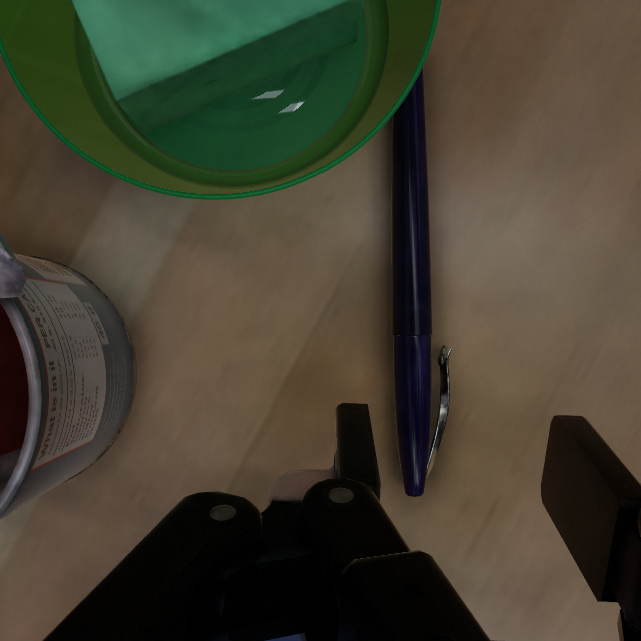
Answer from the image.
Operator: Out of the dark purple pen seen at 415,199 and the metal can seen at 96,397, which is closer in?
Robot: The metal can
Operator: What distance is pixel 618,87 from the camera at?
Robot: 9.6 inches
Operator: Check: pixel 450,502 nearer than 6.3 inches to camera? Yes or no?
Robot: No
